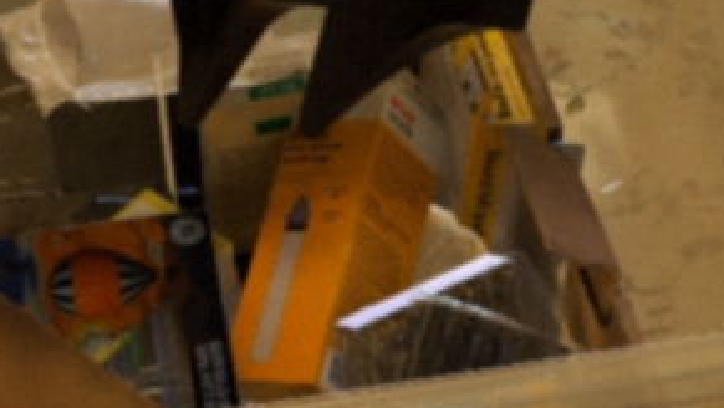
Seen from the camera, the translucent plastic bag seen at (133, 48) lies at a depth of 80.2 cm.
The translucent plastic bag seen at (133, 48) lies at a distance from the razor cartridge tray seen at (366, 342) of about 14.4 cm.
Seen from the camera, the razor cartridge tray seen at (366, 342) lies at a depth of 77.3 cm.
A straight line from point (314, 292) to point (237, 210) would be 9.8 cm long.
